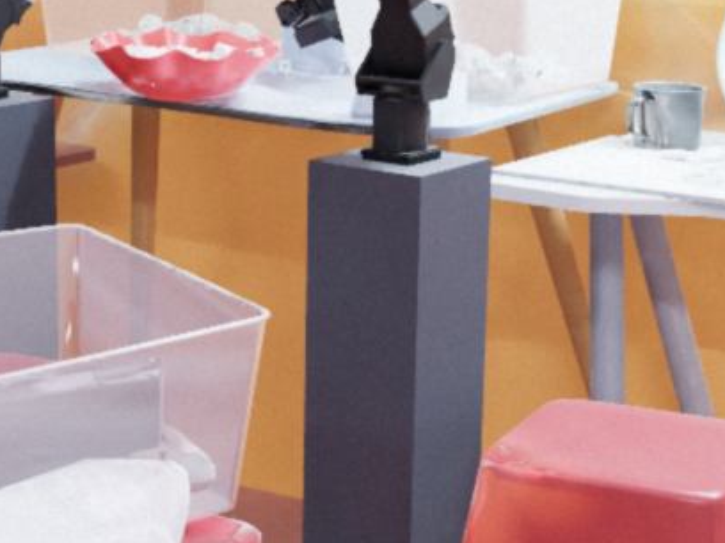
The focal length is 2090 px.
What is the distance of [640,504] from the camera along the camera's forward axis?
1937 mm

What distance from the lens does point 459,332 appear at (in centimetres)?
221.5

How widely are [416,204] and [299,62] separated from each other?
0.760 meters

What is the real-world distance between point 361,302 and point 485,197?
17.8 cm

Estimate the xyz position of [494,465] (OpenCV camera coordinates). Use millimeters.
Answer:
(127, 187, 2002)

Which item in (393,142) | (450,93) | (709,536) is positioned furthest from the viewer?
(450,93)

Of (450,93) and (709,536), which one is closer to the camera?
(709,536)

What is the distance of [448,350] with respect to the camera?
86.71 inches

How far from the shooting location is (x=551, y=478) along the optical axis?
1.970 m

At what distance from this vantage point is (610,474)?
1.969 metres

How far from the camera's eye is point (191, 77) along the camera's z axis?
2.487 m

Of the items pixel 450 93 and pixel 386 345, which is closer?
pixel 386 345

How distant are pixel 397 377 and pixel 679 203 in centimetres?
37.2

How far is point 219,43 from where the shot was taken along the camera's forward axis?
8.748 feet

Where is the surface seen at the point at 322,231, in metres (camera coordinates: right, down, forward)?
(-0.042, -0.042, 2.188)

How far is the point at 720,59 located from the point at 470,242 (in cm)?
50.3

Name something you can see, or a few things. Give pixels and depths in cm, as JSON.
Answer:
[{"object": "empty red plastic stool", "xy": [578, 494], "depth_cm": 196.0}]

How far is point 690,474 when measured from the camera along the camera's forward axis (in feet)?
6.503
